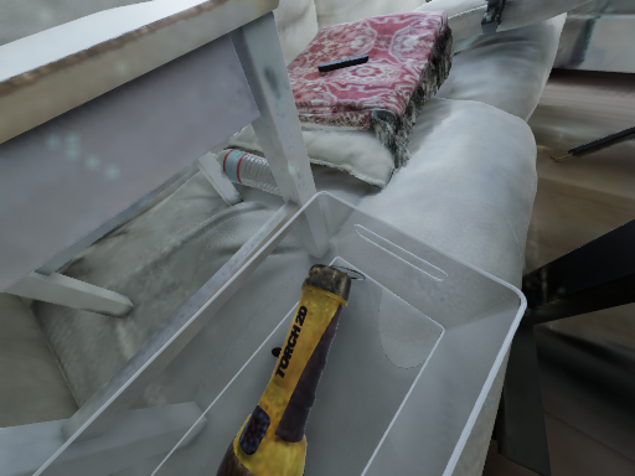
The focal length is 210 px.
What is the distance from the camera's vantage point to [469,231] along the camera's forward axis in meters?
0.27

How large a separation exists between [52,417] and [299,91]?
637 millimetres

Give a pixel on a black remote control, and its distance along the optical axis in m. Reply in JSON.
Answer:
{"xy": [329, 68], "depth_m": 0.450}

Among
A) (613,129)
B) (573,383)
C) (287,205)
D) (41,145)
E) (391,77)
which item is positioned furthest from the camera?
(613,129)

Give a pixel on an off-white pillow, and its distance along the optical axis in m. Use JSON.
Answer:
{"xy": [370, 151], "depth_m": 0.365}

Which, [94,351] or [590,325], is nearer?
[94,351]

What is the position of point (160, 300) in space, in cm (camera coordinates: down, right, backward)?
(10.4, -26.2, -34.4)

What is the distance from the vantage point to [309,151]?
1.289ft

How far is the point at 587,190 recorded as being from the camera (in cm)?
79.6

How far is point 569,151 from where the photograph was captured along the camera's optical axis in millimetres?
899

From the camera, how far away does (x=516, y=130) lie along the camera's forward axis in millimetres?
411

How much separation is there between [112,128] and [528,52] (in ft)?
3.21

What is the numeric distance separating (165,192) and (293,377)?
0.55m

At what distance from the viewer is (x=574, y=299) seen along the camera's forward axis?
1.172 feet

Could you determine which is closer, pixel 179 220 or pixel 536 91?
pixel 179 220

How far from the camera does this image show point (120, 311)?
338mm

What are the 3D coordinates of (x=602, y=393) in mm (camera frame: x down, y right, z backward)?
(374, 683, -495)

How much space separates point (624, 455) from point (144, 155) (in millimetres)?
958

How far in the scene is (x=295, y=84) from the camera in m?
0.45

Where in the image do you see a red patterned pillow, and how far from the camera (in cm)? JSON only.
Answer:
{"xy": [428, 39], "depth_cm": 43.6}
